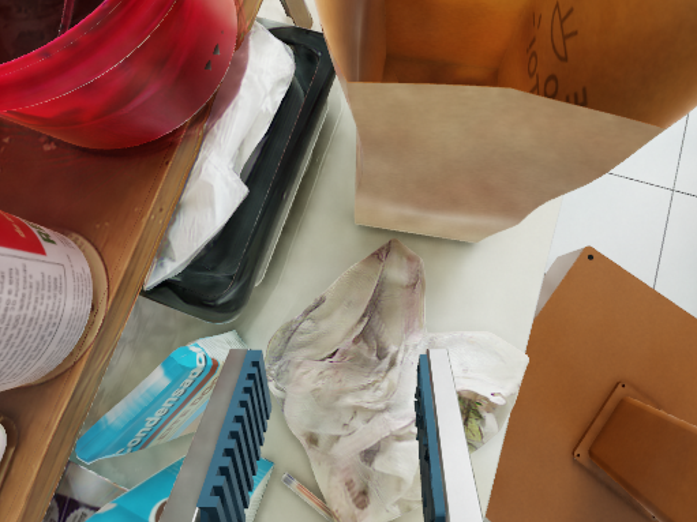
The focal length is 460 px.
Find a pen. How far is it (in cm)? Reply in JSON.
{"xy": [315, 500], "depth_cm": 38.2}
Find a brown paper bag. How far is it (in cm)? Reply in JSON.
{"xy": [464, 70], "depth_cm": 46.6}
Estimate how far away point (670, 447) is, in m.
0.674
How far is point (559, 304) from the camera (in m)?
0.949
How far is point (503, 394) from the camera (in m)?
0.350
